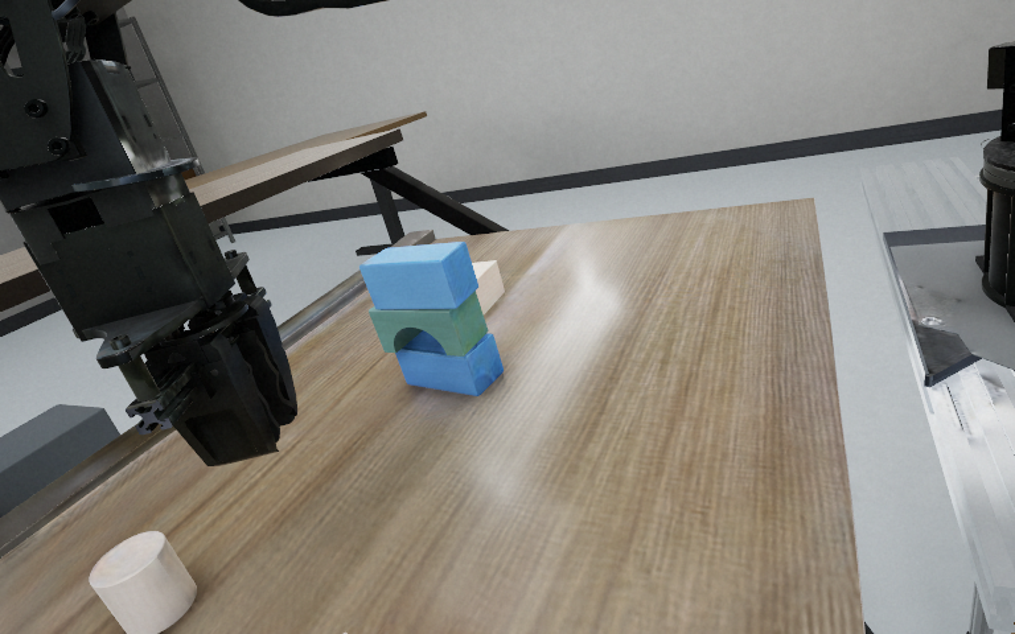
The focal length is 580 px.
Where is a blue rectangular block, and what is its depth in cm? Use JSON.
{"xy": [428, 287], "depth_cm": 31.9}
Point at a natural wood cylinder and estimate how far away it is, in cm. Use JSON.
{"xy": [152, 588], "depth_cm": 23.3}
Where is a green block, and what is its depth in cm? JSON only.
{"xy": [464, 336], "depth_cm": 33.4}
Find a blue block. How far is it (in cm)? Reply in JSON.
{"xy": [457, 375], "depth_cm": 34.5}
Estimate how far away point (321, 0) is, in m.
0.203
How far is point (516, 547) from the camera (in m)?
0.235
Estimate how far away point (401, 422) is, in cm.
34.2
